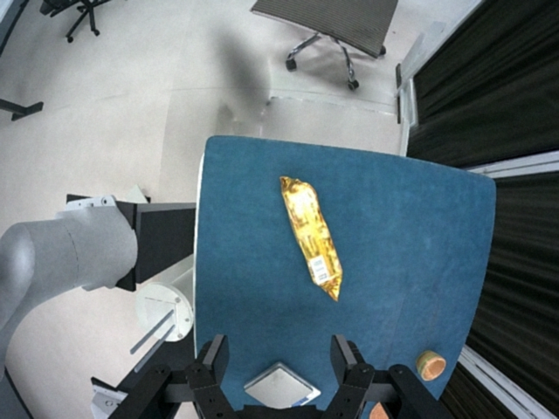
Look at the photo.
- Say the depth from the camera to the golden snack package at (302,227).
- About 0.325 m.
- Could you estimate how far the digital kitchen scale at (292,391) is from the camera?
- About 0.376 m.
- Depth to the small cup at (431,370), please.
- About 0.364 m.
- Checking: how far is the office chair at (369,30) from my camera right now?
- About 0.629 m.
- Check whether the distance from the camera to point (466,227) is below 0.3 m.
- No.
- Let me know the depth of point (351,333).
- About 0.388 m.
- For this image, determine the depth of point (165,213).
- About 0.491 m.
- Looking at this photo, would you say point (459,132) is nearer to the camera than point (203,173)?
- No.
